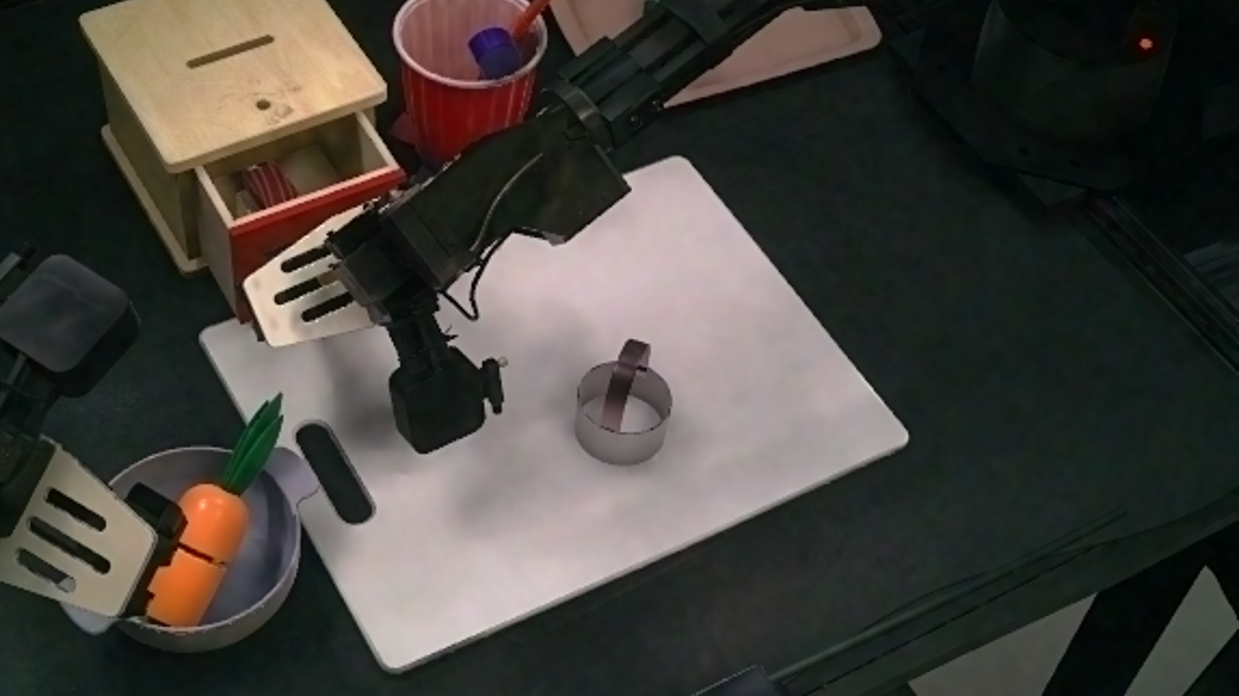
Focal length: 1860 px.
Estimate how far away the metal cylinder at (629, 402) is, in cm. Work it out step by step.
Actual span ~ 5.8 cm
Edge pixels: (577, 392), (670, 411)
Span in pixels = sqrt((670 - 577)**2 + (411 - 392)**2) = 95 px
Depth = focal length * actual span / span in pixels = 1860 * 5.8 / 95 = 113.6 cm
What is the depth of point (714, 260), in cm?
122.7
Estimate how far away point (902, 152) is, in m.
1.31
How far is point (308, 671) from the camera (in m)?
1.03
